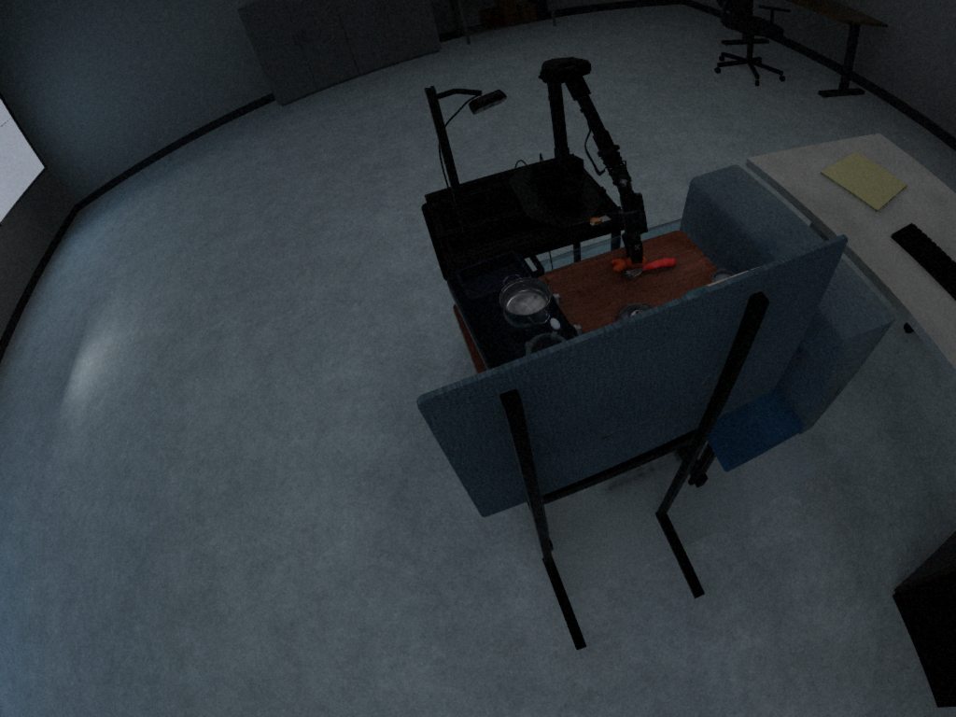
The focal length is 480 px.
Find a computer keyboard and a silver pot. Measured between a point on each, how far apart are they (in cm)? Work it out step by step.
Computer keyboard: at (912, 238), depth: about 84.7 cm
Silver pot: at (532, 302), depth: about 92.2 cm
Difference across the image: about 105.2 cm
Depth difference = 92.2 - 84.7 = 7.5 cm
Straight-line distance = sqrt(difference across the image^2 + depth difference^2) = sqrt(105.2^2 + 7.5^2) = 105.5 cm
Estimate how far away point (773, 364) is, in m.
0.785
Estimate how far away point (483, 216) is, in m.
1.254
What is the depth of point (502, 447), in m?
0.662
